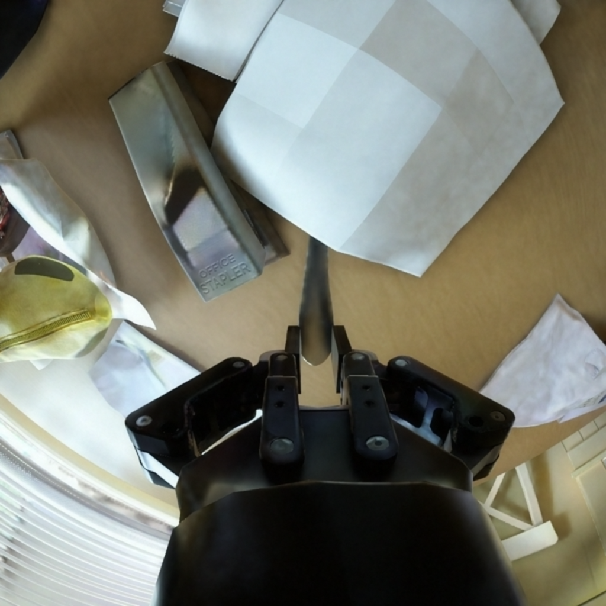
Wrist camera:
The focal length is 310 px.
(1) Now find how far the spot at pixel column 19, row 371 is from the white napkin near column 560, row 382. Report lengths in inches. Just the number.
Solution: 26.1
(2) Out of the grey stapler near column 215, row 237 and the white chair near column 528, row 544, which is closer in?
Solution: grey stapler
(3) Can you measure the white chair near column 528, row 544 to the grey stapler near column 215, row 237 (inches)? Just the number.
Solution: 48.2
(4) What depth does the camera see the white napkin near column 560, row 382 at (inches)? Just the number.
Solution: 9.9
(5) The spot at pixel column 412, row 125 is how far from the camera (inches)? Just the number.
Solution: 4.2
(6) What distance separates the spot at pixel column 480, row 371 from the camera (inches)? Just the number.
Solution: 10.2
